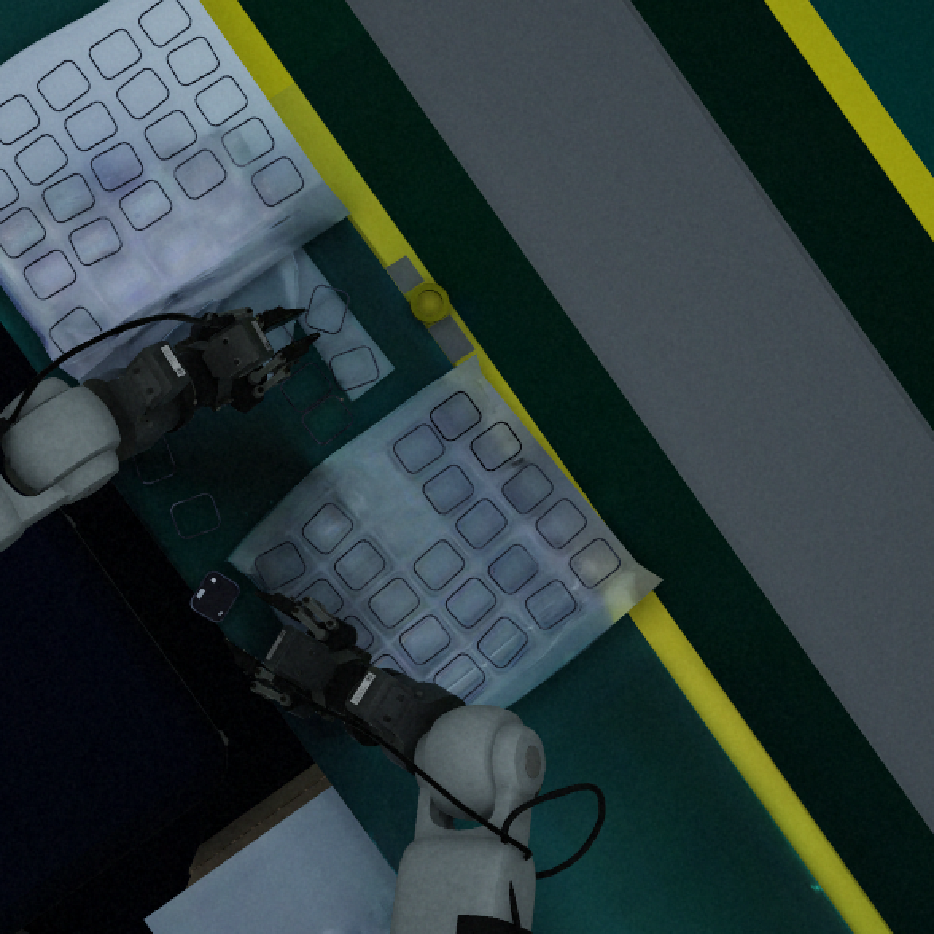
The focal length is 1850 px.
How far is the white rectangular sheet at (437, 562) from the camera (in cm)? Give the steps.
True span ≈ 29.3 cm
Edges: (342, 446), (538, 685)
Apparent span = √((538 − 342)² + (685 − 446)²) = 309 px
Distance = focal length × true span ÷ apparent span = 1850 × 29.3 ÷ 309 = 175.4 cm
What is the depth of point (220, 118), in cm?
172.3
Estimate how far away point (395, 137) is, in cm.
178.2
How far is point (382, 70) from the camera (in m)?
1.782
